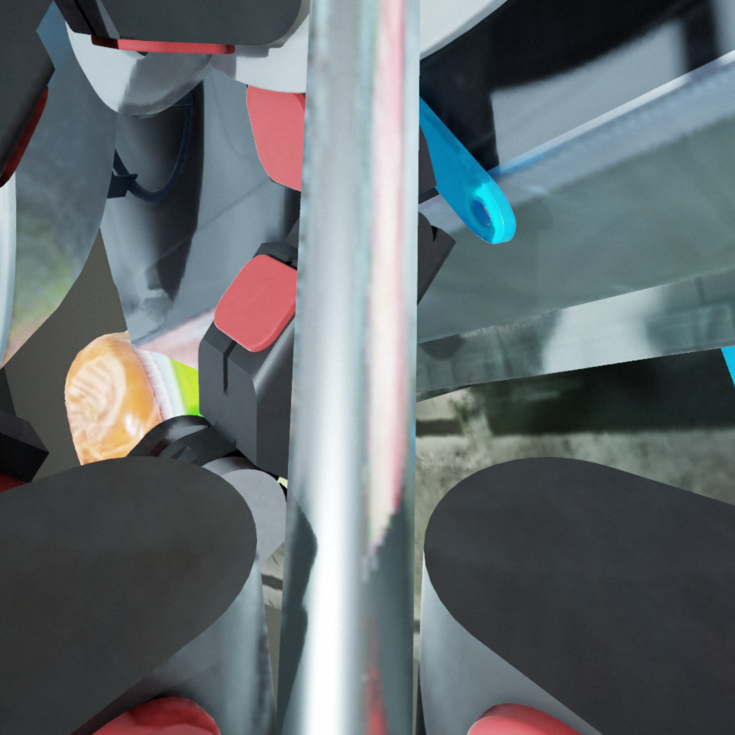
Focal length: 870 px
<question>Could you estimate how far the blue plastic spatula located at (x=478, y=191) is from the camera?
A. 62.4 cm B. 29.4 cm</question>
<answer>B. 29.4 cm</answer>
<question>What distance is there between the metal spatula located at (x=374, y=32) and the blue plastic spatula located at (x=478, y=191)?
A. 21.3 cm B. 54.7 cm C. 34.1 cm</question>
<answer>A. 21.3 cm</answer>
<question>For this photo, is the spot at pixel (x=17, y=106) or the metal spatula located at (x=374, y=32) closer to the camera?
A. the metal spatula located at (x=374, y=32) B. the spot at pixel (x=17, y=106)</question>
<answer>A. the metal spatula located at (x=374, y=32)</answer>
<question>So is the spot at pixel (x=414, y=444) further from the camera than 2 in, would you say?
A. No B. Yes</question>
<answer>B. Yes</answer>
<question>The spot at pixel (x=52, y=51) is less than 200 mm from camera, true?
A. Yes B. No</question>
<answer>B. No</answer>
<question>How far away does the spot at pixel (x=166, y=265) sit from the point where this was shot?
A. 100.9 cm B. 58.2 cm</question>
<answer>B. 58.2 cm</answer>
